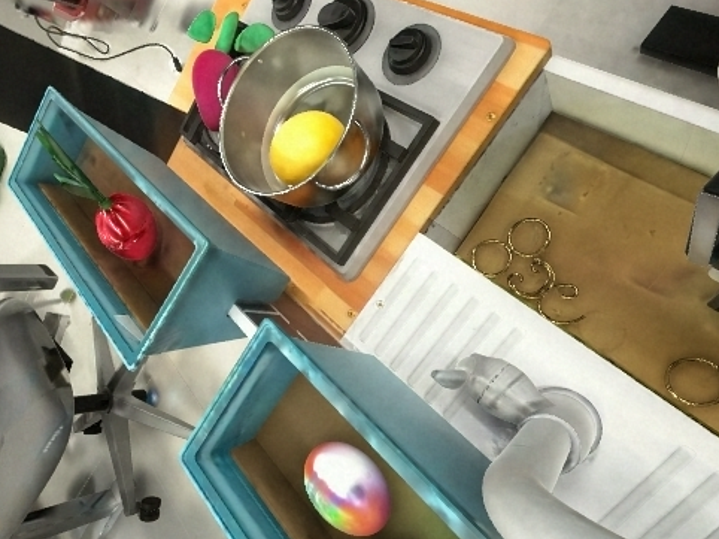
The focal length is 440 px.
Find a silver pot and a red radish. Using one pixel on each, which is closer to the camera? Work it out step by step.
Silver pot: at (330, 82), depth ≈ 37.9 cm
Red radish: at (136, 241), depth ≈ 32.4 cm
Depths: 32.4 < 37.9
Closer to the camera: red radish
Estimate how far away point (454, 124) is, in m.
0.342
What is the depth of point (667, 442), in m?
0.258
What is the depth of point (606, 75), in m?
0.306
